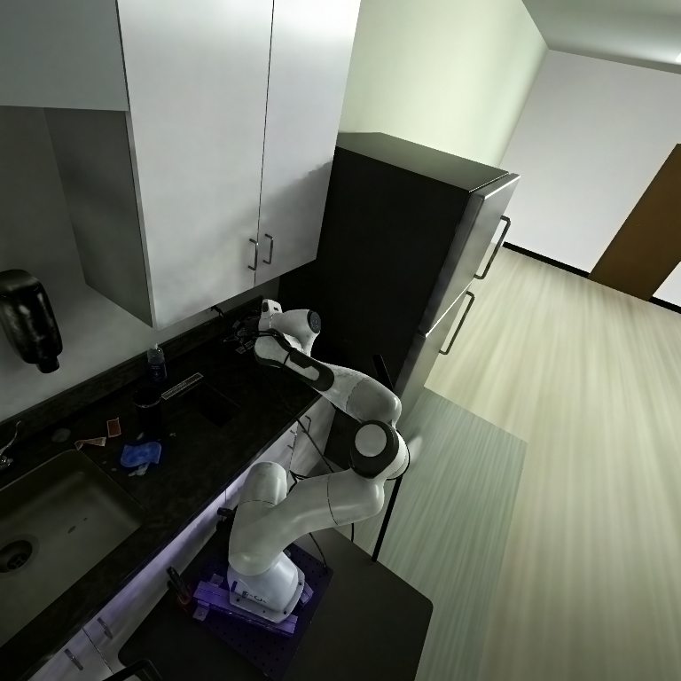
<question>How distant is the cabinet door at column 206, row 205 from the black cup at column 148, row 397 in cm? Digits only.</question>
<answer>69.9</answer>
<question>How distant is the bottle at column 157, row 376 from the blue sponge at column 146, row 451 in cm? Digits only.</question>
<answer>34.2</answer>
<question>How distant is the spot at pixel column 213, row 263 from the spot at pixel column 152, row 618 in cm? Digits only.</question>
<answer>99.4</answer>
<question>How distant is the spot at pixel column 284, row 224 from the spot at pixel column 232, row 178 in cm? Digits only.</question>
<answer>31.2</answer>
<question>How distant is the spot at pixel column 291, row 509 from the spot at pixel column 37, row 63 in cm? Digits only.</question>
<answer>90.7</answer>
<question>Tell me the distance between the camera and the blue sponge at column 146, row 451. In cm, please. Digits only.</question>
<answer>121.1</answer>
